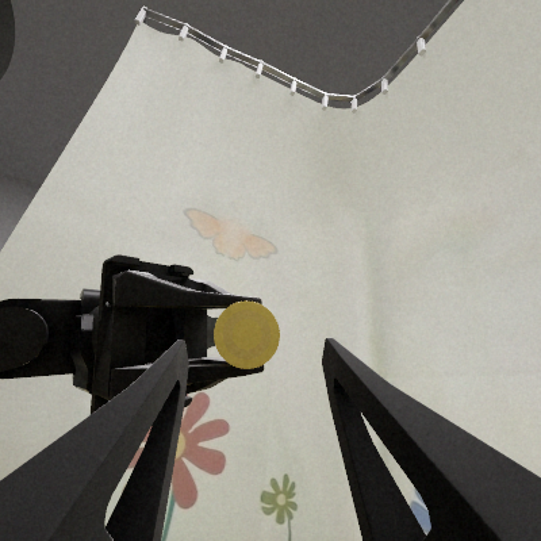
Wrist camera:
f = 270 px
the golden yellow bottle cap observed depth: 11.9 centimetres
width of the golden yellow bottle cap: 2.9 centimetres
